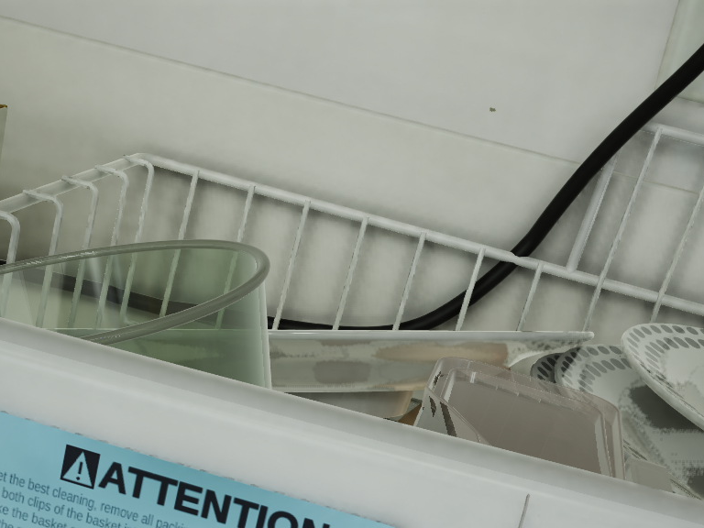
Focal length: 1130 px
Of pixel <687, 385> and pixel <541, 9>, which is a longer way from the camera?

pixel <541, 9>

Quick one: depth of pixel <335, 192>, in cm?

66.7 cm

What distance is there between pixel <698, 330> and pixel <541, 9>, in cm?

20.6 cm

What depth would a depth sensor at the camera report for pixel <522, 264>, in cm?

64.6 cm

